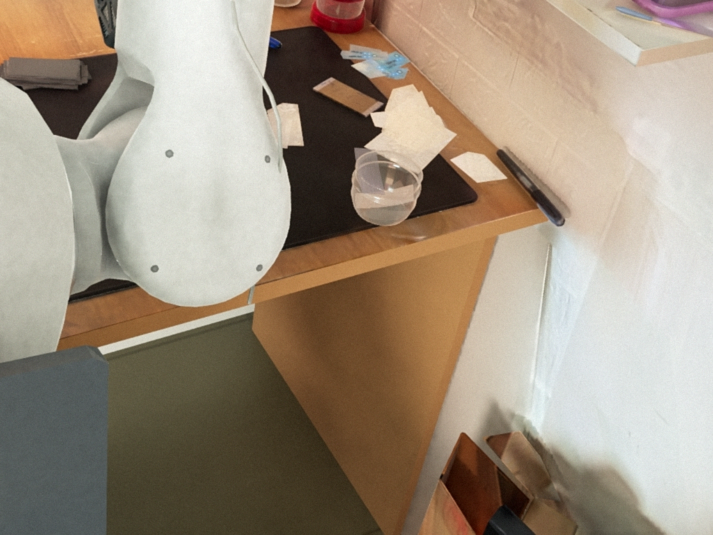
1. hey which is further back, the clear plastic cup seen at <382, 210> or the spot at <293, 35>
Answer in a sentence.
In this photo, of the clear plastic cup seen at <382, 210> and the spot at <293, 35>, the more distant one is the spot at <293, 35>.
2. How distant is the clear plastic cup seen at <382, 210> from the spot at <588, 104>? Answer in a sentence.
As the crow flies, the spot at <588, 104> to the clear plastic cup seen at <382, 210> is 0.25 m.
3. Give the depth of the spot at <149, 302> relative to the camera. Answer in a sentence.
The z-distance from the camera to the spot at <149, 302> is 0.95 m.
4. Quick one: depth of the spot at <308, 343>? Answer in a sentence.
From the viewpoint of this photo, the spot at <308, 343> is 1.79 m away.
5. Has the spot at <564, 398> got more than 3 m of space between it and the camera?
No.
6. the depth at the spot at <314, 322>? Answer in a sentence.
The spot at <314, 322> appears at a camera distance of 1.75 m.
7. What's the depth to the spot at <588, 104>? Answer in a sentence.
The distance between the lens and the spot at <588, 104> is 1.08 m.
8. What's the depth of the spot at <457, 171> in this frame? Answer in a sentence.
The camera is separated from the spot at <457, 171> by 1.18 m.
